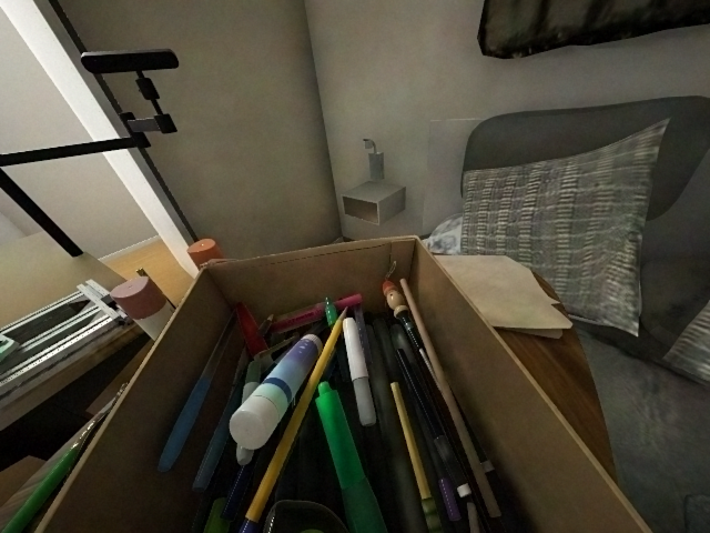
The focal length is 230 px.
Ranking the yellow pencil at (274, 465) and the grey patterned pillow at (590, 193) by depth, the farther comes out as the grey patterned pillow.
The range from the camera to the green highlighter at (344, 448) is 0.131 meters.
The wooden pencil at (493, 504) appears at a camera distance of 0.112 meters.
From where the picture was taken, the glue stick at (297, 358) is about 0.165 meters away.
